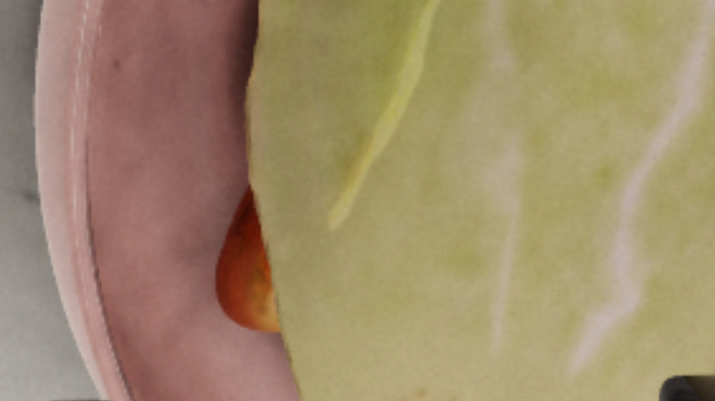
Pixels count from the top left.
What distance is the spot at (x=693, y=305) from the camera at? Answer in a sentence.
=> From where the picture was taken, the spot at (x=693, y=305) is about 30.6 cm away.
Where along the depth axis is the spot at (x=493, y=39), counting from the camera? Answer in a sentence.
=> In this image, the depth of the spot at (x=493, y=39) is roughly 25.2 cm.
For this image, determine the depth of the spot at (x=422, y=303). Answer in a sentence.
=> Looking through the camera, the spot at (x=422, y=303) is about 26.2 cm away.
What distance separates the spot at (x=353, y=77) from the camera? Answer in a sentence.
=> In this image, the depth of the spot at (x=353, y=77) is roughly 24.0 cm.
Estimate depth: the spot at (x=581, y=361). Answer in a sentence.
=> In camera coordinates, the spot at (x=581, y=361) has a depth of 29.1 cm.
